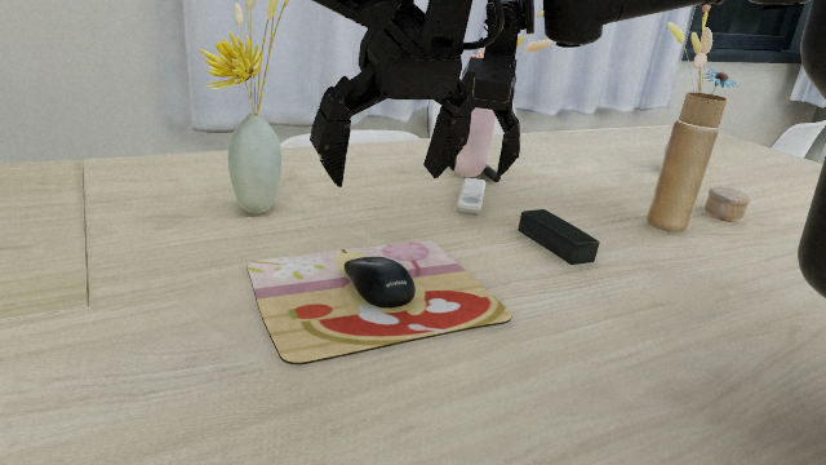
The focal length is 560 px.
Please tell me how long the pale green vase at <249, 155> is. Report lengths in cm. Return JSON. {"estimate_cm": 14}
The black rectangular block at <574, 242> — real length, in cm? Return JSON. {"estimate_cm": 12}
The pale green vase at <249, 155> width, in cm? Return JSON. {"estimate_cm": 7}
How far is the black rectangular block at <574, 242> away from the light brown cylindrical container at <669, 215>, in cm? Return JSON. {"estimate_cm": 24}
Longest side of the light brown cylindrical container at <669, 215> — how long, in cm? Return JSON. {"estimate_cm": 22}
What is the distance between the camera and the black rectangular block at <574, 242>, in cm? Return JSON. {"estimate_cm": 74}
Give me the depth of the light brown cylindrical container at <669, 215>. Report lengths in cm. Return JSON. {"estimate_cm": 88}
